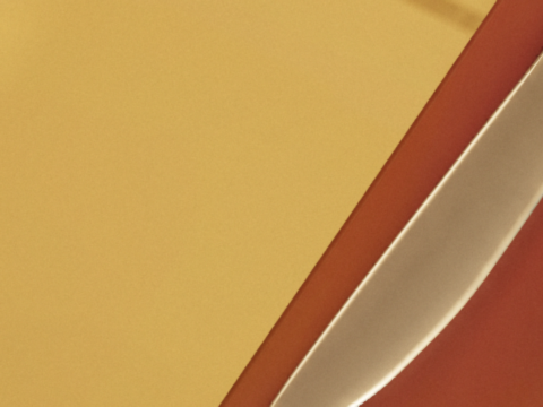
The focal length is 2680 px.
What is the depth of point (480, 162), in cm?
55.3
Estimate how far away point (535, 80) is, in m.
0.562
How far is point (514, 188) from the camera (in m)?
0.551
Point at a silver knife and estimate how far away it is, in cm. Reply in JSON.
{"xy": [477, 211], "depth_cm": 54.8}
